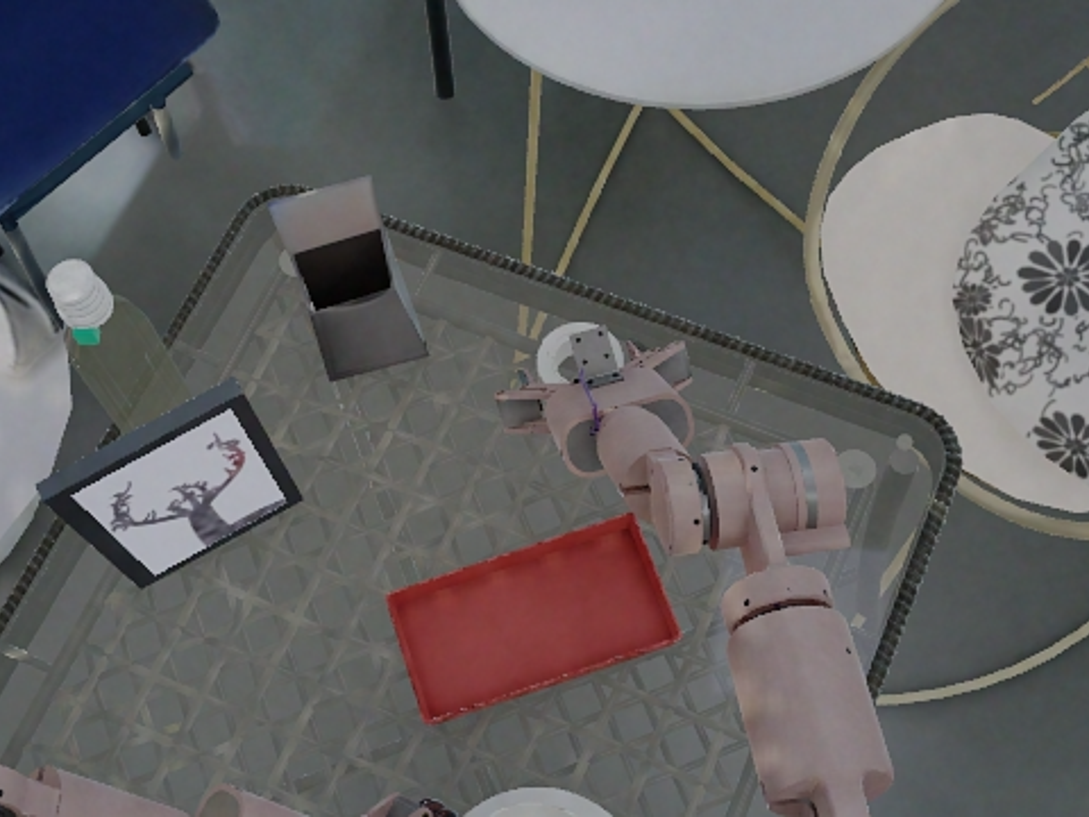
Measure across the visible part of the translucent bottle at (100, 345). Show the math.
Actual size: about 6.2 cm
Edge pixels: (72, 363), (147, 318)
Size in pixels = sqrt((147 - 72)^2 + (363 - 318)^2) = 87 px
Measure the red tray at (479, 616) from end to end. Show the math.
Actual size: about 20.0 cm
Edge pixels: (404, 661), (658, 576)
Size in pixels = sqrt((658 - 404)^2 + (661 - 576)^2) = 268 px
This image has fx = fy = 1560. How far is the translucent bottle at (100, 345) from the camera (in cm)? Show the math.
Depth = focal length * actual size / size in pixels = 1560 * 6.2 / 87 = 111.2 cm
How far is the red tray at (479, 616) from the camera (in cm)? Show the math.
Depth = focal length * actual size / size in pixels = 1560 * 20.0 / 268 = 116.4 cm
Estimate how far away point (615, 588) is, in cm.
117.2
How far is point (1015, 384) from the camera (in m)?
1.414
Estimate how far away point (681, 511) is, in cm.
87.3
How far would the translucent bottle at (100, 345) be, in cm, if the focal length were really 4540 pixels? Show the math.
Depth = focal length * actual size / size in pixels = 4540 * 6.2 / 87 = 323.5 cm
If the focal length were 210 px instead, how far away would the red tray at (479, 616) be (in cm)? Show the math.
Depth = focal length * actual size / size in pixels = 210 * 20.0 / 268 = 15.7 cm
